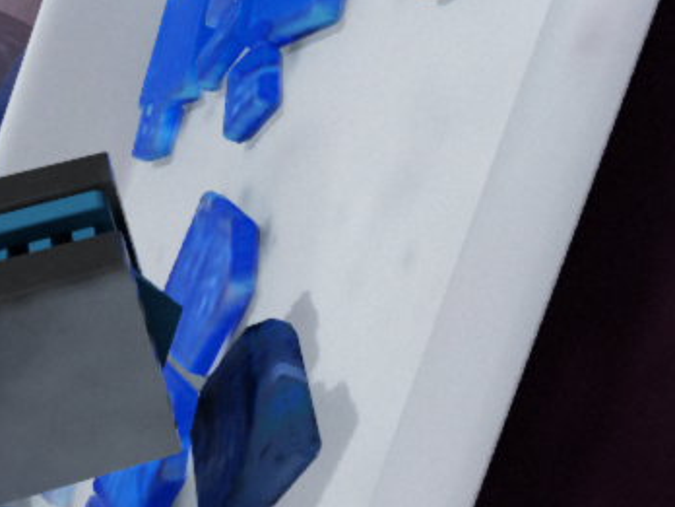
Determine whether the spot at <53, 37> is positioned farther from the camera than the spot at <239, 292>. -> yes
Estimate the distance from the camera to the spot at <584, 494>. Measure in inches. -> approx. 3.1 inches
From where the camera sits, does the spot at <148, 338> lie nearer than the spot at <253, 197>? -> yes
